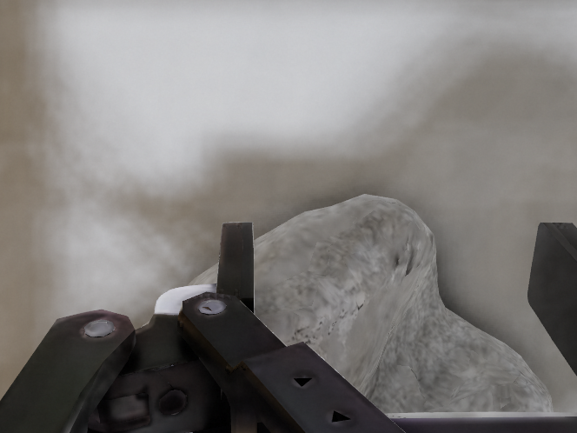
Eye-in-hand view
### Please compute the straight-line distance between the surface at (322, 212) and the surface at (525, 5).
4 in

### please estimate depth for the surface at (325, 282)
7 in

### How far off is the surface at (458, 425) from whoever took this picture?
4 in

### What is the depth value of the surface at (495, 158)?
9 in

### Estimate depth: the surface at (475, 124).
9 in

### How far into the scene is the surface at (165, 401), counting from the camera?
5 in

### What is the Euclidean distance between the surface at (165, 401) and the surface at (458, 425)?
2 in

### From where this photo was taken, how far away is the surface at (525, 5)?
9 in

